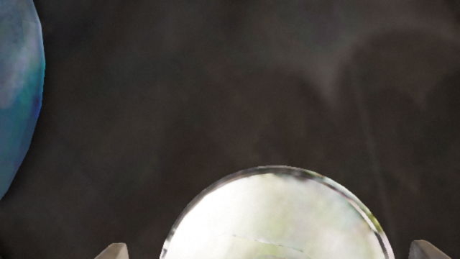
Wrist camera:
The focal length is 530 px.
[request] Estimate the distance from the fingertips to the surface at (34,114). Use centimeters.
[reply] 14.2
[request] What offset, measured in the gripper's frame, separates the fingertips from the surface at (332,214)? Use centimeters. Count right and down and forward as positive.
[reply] +1.5, -0.5, +1.1
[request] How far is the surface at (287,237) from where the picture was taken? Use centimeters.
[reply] 12.0
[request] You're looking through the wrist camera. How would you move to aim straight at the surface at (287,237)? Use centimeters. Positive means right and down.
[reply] +0.5, +0.0
